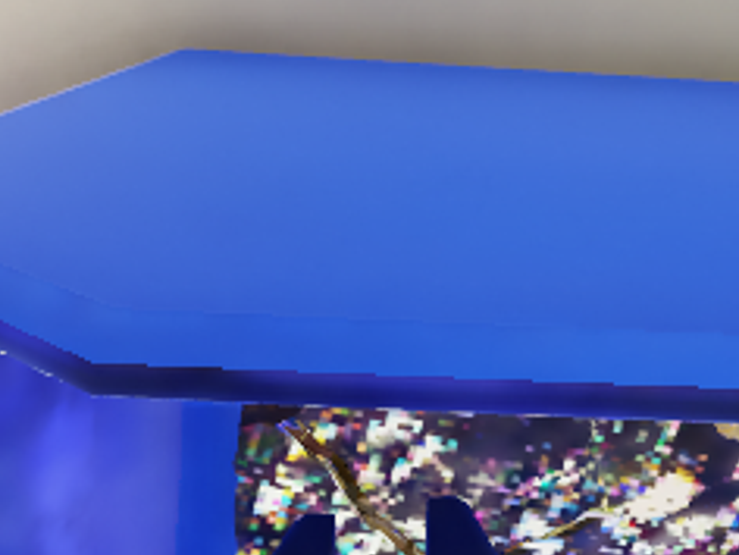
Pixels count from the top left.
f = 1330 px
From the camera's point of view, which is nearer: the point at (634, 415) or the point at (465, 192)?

the point at (634, 415)

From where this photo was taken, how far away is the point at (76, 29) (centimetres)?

12.6 cm

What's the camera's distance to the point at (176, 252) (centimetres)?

9.0 cm

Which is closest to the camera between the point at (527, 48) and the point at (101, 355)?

the point at (101, 355)

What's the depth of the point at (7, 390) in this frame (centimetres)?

12.2 cm

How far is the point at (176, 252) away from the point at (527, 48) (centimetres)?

4.8 cm

